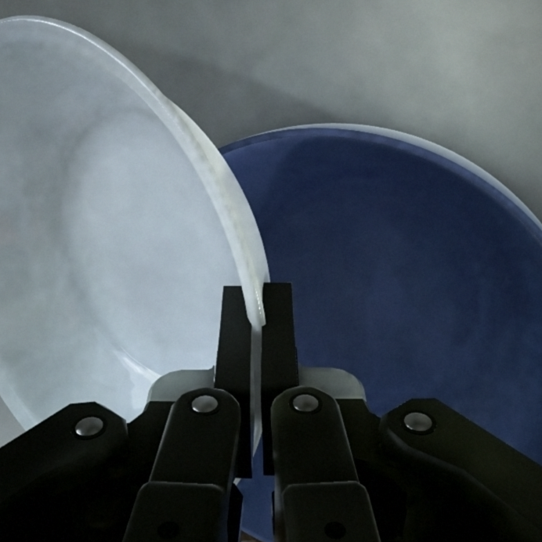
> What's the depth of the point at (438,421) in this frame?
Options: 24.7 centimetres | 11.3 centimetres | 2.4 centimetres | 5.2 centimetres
11.3 centimetres
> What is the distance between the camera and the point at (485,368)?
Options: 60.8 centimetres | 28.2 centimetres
28.2 centimetres
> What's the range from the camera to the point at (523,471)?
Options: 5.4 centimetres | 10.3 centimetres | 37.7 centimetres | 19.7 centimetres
10.3 centimetres
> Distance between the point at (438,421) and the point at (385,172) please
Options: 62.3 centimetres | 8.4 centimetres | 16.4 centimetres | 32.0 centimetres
16.4 centimetres
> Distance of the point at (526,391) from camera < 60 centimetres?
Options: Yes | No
Yes
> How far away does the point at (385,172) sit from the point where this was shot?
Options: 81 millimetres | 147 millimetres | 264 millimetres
264 millimetres
